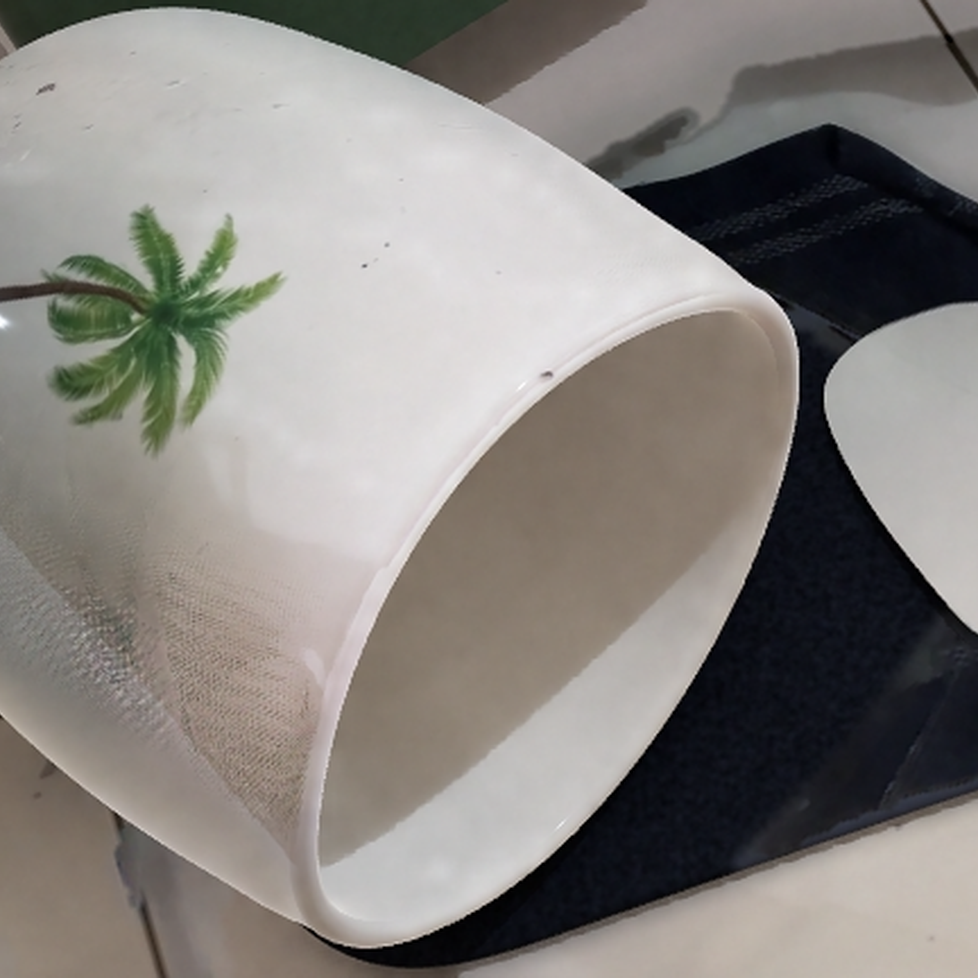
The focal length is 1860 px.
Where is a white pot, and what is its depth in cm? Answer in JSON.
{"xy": [302, 621], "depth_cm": 43.1}
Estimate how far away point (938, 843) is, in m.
0.61
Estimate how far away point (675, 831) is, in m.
0.61
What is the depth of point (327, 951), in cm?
60.8
